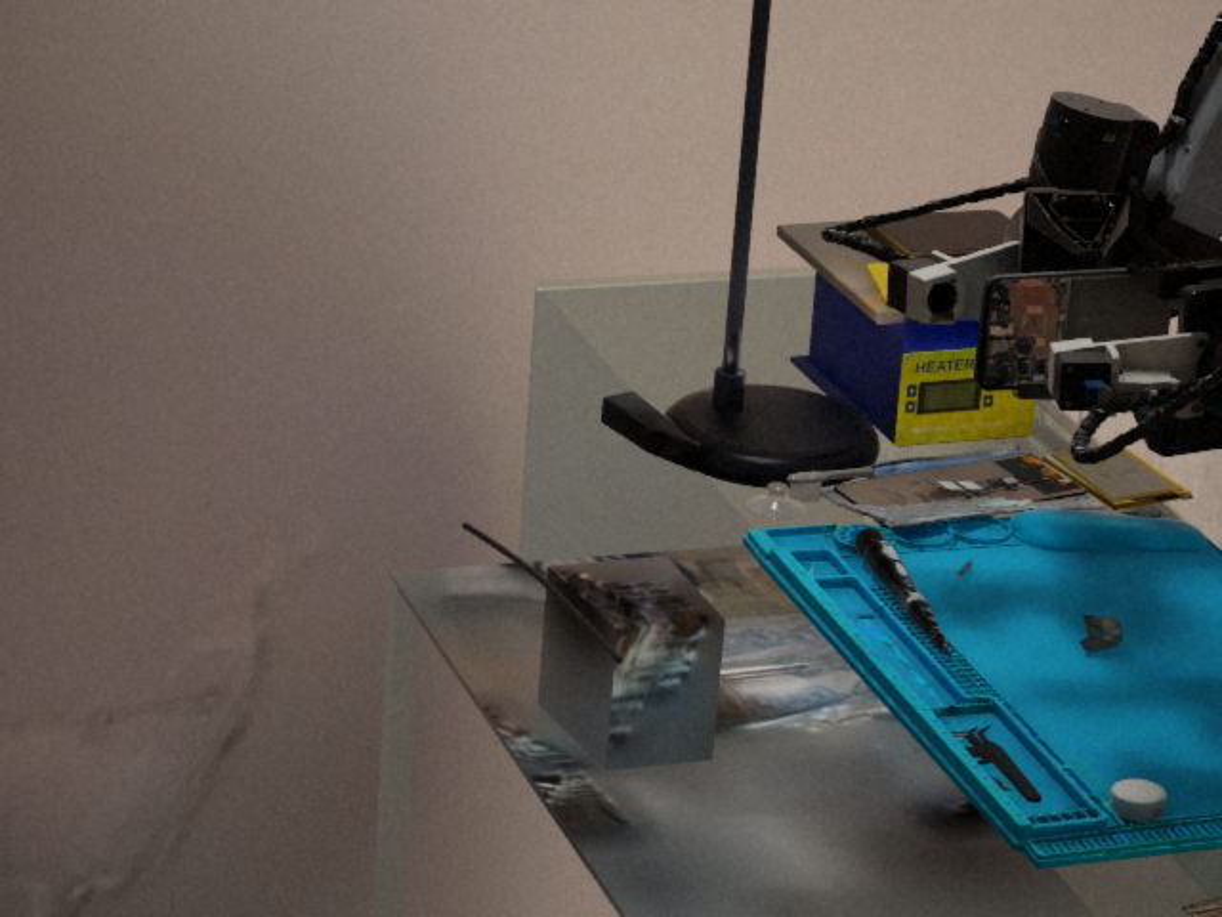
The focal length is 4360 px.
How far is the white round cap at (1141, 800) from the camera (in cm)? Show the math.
Real span ~ 3.2 cm
Edge pixels: (1109, 800), (1166, 800)
Span in the image = 1166 - 1109 = 57 px
Distance = focal length * real span / span in the image = 4360 * 3.2 / 57 = 244.8 cm
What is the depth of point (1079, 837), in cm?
248.0
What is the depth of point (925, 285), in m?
2.711
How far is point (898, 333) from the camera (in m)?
3.005
